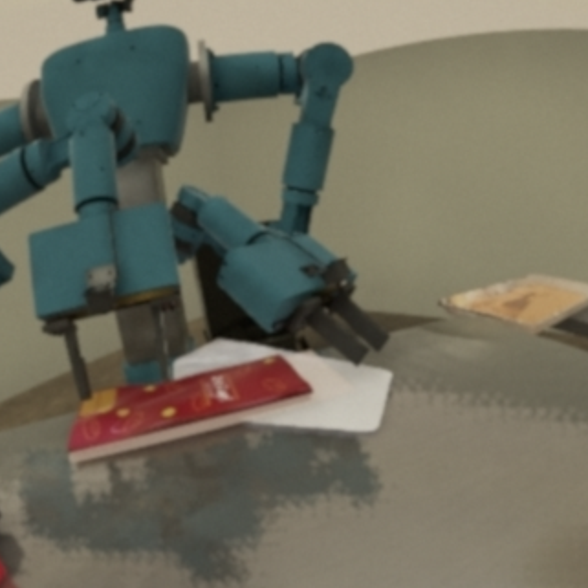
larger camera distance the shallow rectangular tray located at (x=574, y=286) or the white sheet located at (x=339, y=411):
the shallow rectangular tray
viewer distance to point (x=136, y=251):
352 mm
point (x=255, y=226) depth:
472 mm
